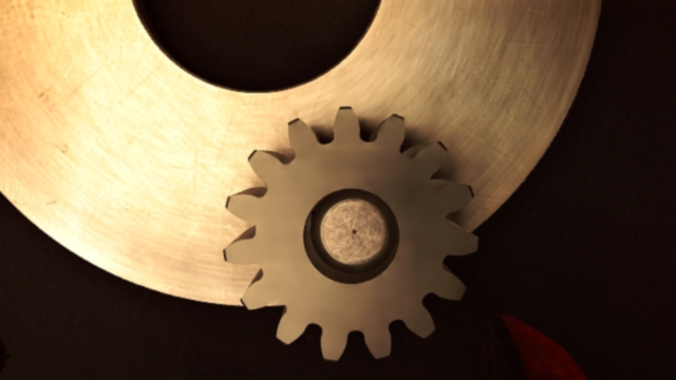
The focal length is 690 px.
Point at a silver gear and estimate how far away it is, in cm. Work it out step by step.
Position in the image: (374, 164)
Opposite edges: (235, 238), (463, 228)
Size in the image = √((463 - 235)² + (238 - 228)²) = 228 px
Physical size ≈ 3.8 cm
Distance = focal length × physical size / size in the image = 690 × 3.8 / 228 = 11.5 cm
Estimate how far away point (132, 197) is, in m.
0.138
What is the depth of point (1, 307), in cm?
14.8
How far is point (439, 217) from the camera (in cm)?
11.3
